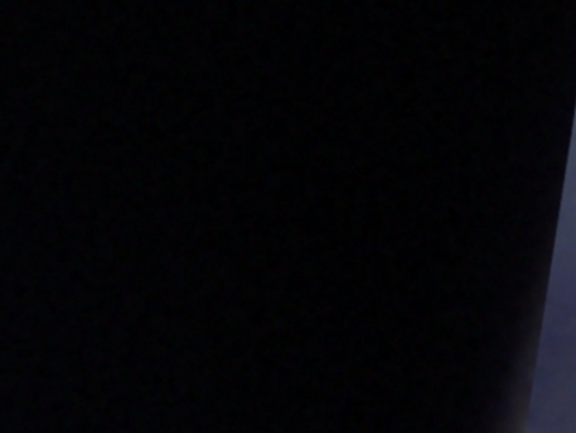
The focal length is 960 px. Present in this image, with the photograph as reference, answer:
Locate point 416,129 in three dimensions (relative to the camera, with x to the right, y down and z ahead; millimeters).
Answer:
(4, -3, 30)

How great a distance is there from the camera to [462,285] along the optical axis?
0.031 meters

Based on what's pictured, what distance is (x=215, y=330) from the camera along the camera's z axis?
0.093 ft

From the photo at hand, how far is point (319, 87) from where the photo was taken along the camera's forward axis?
0.029m

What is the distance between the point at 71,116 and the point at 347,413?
1.2cm

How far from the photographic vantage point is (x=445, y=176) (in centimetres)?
3.0

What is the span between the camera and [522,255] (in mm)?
35

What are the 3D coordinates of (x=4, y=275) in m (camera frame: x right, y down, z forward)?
(-0.008, 0.002, 0.026)

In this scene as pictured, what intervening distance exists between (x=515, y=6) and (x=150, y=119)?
12 millimetres

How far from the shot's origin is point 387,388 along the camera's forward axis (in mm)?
30

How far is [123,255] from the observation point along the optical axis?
0.027m

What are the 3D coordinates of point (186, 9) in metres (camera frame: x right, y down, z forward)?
(-0.003, -0.006, 0.027)

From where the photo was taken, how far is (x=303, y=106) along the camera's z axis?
29 millimetres

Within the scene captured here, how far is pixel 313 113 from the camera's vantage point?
2.9 centimetres

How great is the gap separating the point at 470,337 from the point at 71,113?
15 millimetres
